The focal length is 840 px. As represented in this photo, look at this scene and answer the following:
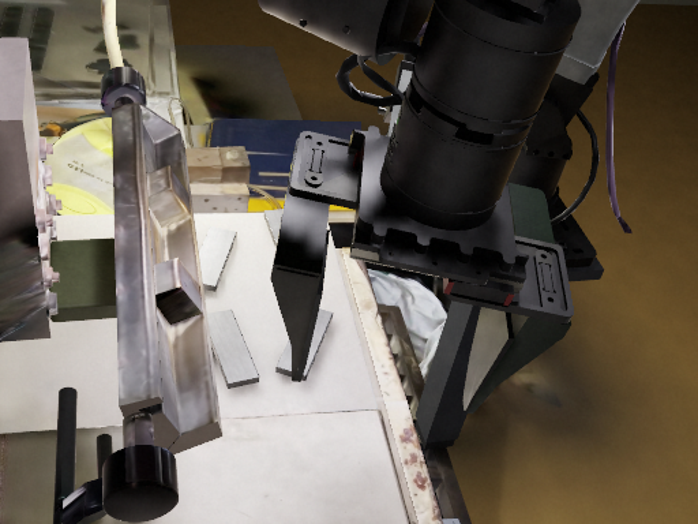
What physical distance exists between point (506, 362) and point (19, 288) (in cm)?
25.7

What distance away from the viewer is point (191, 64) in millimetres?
1670

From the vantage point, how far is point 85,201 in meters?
0.871

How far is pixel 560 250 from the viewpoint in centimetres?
41.8

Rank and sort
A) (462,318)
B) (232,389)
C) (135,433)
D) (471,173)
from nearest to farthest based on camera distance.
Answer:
1. (471,173)
2. (135,433)
3. (232,389)
4. (462,318)

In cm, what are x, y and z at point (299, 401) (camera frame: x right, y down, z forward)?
(-3.5, 9.9, 59.5)

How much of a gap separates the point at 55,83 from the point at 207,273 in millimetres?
682

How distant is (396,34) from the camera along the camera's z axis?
34.7 centimetres

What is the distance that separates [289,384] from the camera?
606mm

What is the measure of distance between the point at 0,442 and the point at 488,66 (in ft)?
1.307

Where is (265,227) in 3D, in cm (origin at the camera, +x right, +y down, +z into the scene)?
(-7.3, -3.0, 73.2)

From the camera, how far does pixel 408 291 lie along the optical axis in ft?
4.433

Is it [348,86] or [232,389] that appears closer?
[348,86]

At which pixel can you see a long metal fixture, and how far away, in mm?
(167, 279), 459 mm

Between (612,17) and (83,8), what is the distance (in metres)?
0.988

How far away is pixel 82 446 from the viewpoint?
21.43 inches

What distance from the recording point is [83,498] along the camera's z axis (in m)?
0.403

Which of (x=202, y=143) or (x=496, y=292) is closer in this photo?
(x=496, y=292)
